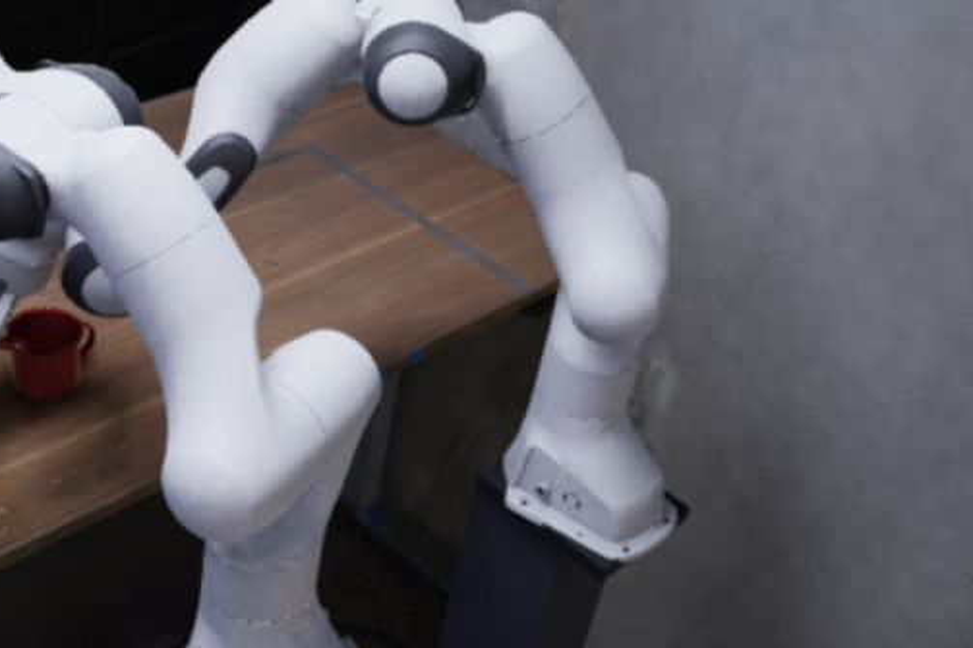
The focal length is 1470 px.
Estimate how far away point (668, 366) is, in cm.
231.0
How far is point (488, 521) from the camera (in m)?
1.846
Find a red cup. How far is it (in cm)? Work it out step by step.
Position in the image: (47, 372)
Opposite edges: (50, 308), (50, 397)
Span in pixels = 397 - 308 = 89 px
Real span ~ 11.4 cm
Distance from the camera = focal length * real span / span in pixels = 1470 * 11.4 / 89 = 188.3 cm
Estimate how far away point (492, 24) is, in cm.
148.8
